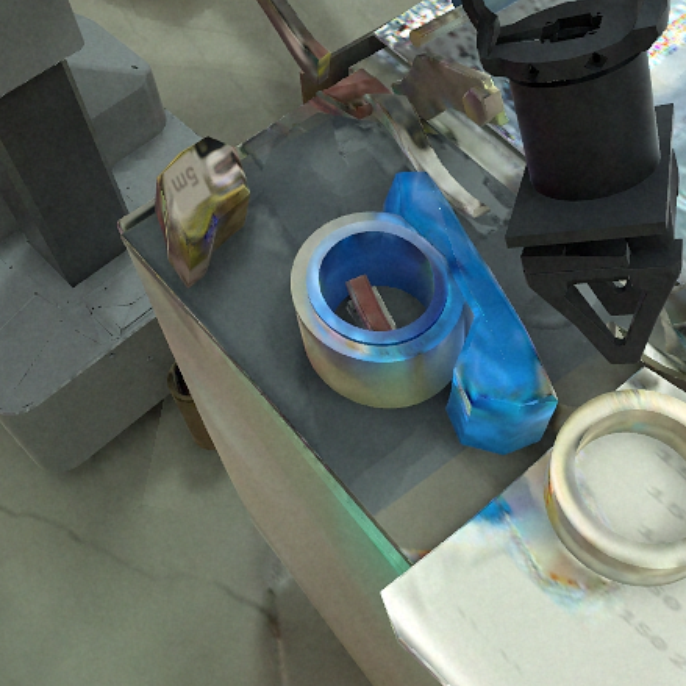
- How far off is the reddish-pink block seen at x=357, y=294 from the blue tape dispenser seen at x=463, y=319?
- About 6.9cm
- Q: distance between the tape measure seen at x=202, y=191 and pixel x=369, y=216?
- About 11.5cm
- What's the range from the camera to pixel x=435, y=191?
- About 53.7cm
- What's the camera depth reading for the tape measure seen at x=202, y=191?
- About 56.9cm
